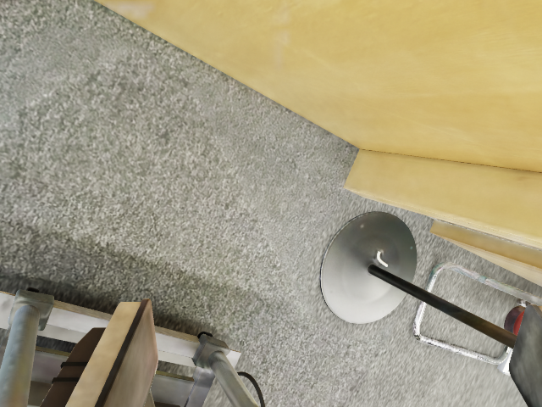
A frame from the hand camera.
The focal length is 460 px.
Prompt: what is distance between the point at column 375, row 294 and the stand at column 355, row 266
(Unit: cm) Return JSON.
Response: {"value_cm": 12.8}

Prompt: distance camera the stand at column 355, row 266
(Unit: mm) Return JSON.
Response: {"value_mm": 1330}

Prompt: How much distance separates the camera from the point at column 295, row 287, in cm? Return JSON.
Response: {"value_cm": 126.9}

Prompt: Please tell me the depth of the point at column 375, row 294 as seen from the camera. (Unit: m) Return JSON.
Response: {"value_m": 1.382}

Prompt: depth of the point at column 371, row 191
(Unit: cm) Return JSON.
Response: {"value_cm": 116.0}

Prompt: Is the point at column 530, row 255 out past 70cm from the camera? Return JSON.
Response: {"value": true}

